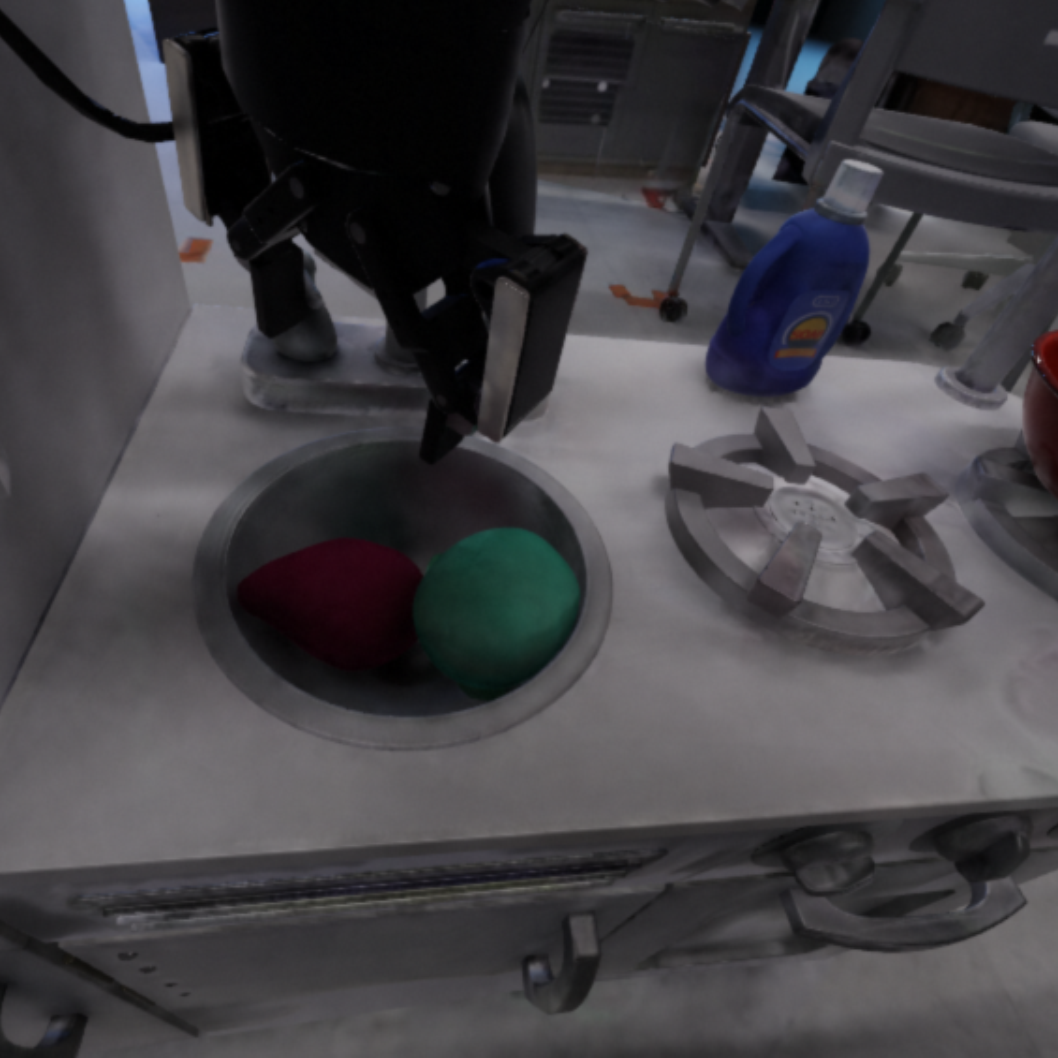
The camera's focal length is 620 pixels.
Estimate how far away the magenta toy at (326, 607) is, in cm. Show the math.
True size ≈ 5.1 cm
Opposite edges: (322, 662), (333, 539)
Apparent size = √((333 − 322)² + (662 − 539)²) = 123 px
Depth = focal length × true size / apparent size = 620 × 5.1 / 123 = 25.7 cm
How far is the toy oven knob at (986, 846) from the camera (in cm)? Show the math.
True size ≈ 2.5 cm
Opposite edges: (980, 822), (994, 879)
Apparent size = √((994 − 980)² + (879 − 822)²) = 59 px
Depth = focal length × true size / apparent size = 620 × 2.5 / 59 = 26.3 cm
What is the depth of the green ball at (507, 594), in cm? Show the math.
True size ≈ 6.5 cm
Opposite edges: (436, 667), (555, 547)
Apparent size = √((555 − 436)² + (667 − 547)²) = 169 px
Depth = focal length × true size / apparent size = 620 × 6.5 / 169 = 23.8 cm
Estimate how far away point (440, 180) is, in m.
0.159
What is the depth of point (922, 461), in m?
0.359
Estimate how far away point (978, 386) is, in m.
0.416
